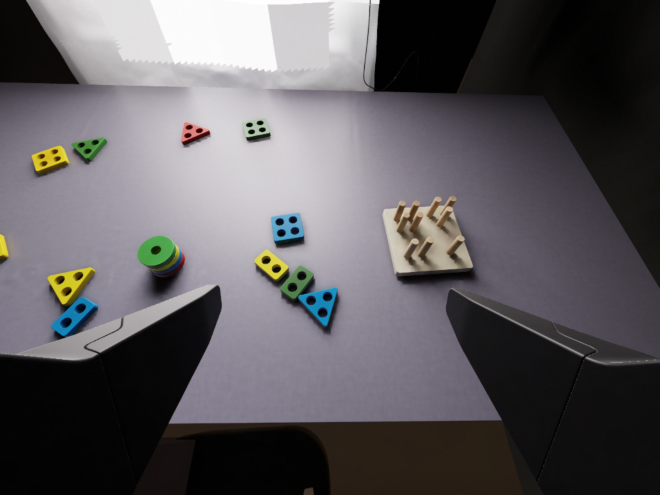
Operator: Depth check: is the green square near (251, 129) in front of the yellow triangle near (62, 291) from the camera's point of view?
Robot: No.
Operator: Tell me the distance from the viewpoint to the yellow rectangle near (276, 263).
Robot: ~38.7cm.
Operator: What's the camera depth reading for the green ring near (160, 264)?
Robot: ~35.6cm.
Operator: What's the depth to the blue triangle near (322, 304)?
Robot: ~36.1cm.
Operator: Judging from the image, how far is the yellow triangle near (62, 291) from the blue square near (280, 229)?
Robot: ~28.7cm.
